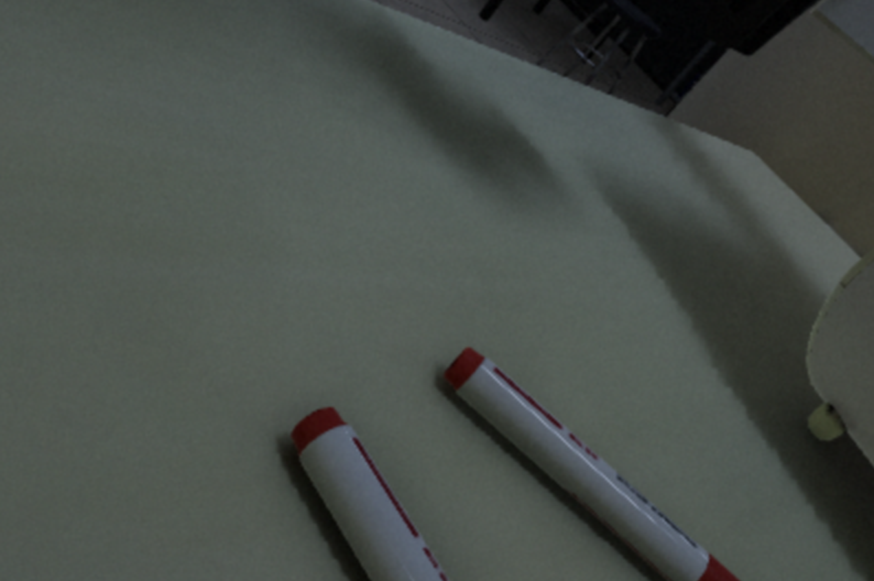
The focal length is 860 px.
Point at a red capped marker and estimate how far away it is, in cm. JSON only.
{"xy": [621, 498], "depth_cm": 27.4}
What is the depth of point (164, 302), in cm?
23.6
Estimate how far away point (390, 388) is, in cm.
26.8
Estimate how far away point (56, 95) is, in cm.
27.6
